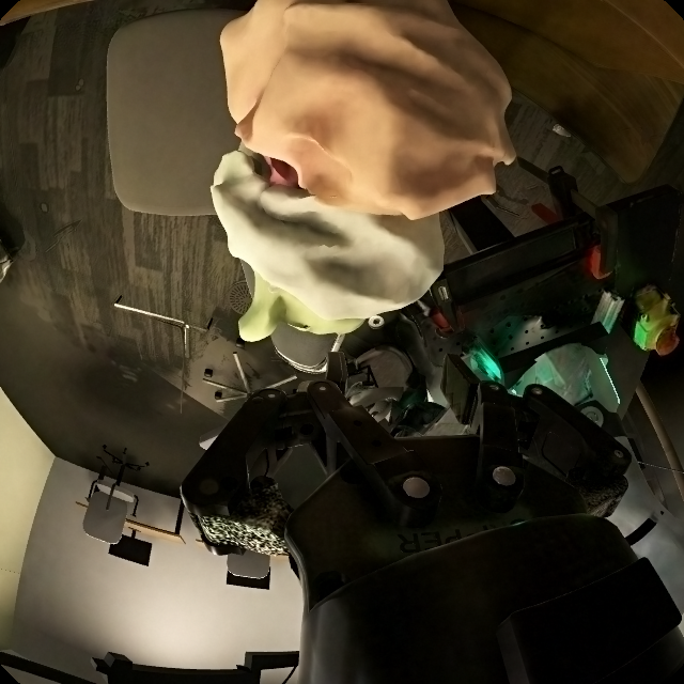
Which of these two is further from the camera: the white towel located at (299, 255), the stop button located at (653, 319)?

The stop button.

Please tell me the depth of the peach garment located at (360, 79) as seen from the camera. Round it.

5 inches.

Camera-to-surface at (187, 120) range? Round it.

21 inches.

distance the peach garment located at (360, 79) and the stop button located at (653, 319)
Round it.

20 inches.

